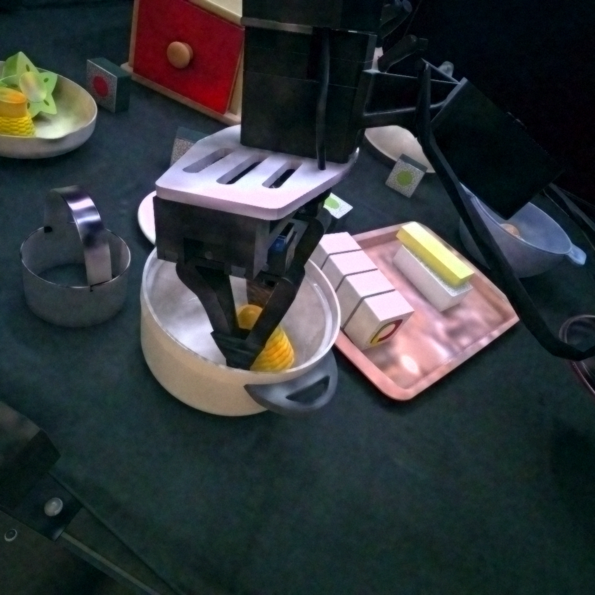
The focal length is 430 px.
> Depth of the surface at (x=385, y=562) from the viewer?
Approximately 225 mm.
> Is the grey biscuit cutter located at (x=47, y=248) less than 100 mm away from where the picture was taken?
Nope.
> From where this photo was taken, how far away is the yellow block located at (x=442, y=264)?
Approximately 385 mm.
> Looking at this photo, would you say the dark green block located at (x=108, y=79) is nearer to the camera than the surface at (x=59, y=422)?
Nope.
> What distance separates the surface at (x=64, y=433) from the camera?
Approximately 214 mm.
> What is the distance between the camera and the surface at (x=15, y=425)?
Approximately 161 mm.
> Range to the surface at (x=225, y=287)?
Approximately 202 mm.
